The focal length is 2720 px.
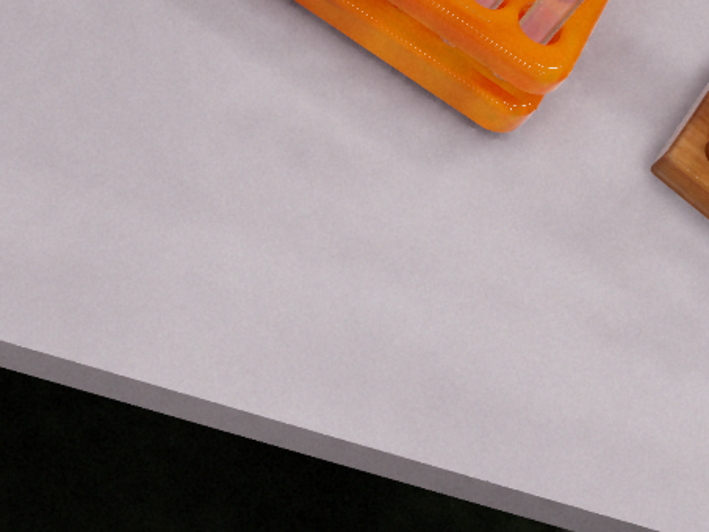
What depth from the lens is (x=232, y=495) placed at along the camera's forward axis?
60.72 inches

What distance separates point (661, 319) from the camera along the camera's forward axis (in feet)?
3.19

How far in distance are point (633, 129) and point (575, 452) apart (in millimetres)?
140

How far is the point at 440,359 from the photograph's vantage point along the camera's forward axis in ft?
3.04

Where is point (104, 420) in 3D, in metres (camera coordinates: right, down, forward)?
(-0.141, 0.087, 1.532)

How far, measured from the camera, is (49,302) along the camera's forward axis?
87.6 centimetres

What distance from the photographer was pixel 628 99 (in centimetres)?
101.2

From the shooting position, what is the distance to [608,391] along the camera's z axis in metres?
0.95

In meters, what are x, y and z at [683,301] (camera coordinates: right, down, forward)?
(0.118, 0.013, 0.980)

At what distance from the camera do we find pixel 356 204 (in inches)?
37.07

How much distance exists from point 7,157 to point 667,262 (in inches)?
9.73

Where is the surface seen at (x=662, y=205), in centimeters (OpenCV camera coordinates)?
(11.3, -2.2, 99.6)

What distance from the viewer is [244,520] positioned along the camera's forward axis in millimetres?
1538

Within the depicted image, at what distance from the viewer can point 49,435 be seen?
4.965 feet

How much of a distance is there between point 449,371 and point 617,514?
75 millimetres
